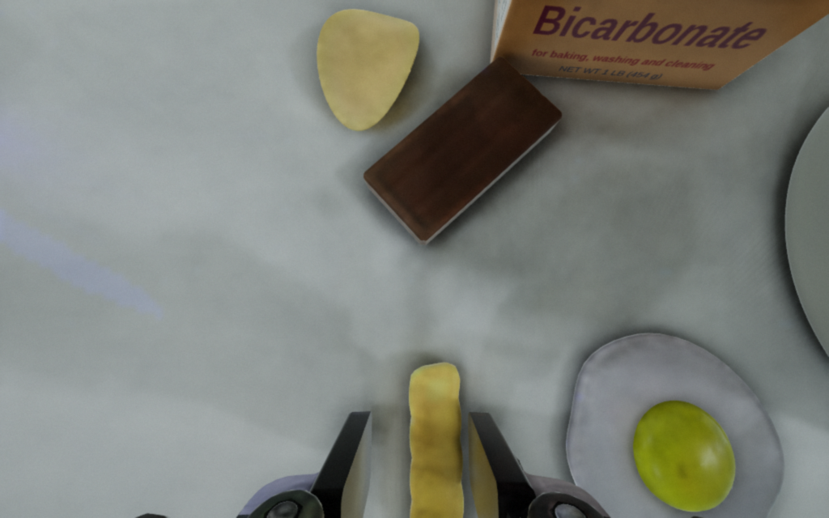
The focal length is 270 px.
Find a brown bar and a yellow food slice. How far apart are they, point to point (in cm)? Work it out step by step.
Brown bar: at (489, 146), depth ≈ 9.4 cm
Yellow food slice: at (382, 55), depth ≈ 10.0 cm
Offset across the image ≈ 5.2 cm
Depth offset = 10.0 - 9.4 = 0.6 cm
Straight-line distance = √(offset across the image² + depth offset²) = √(5.2² + 0.6²) = 5.2 cm
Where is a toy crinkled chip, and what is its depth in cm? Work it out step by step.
Location: (440, 467)
Opposite edges: (409, 440), (460, 440)
Span in pixels = 460 - 409 = 51 px
True span ≈ 1.6 cm
Depth = focal length × true span / span in pixels = 270 × 1.6 / 51 = 8.5 cm
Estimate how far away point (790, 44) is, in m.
0.109
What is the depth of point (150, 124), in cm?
10.9
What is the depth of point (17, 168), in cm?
10.7
